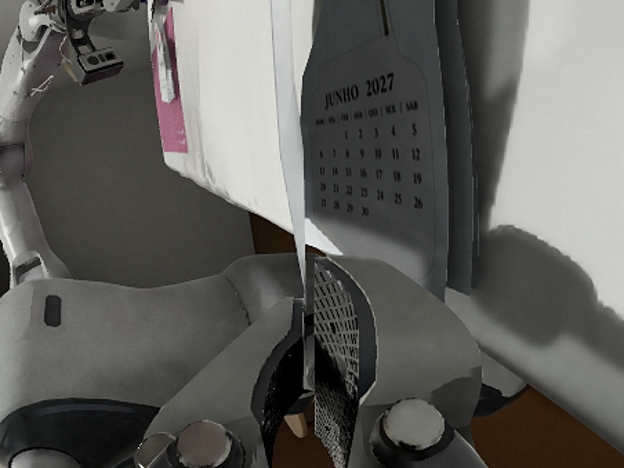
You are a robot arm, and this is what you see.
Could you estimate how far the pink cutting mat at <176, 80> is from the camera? 45.3 cm
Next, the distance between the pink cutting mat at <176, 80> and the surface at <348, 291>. 50.5 cm
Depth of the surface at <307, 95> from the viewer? 14.4 cm
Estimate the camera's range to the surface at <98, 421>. 31.7 cm
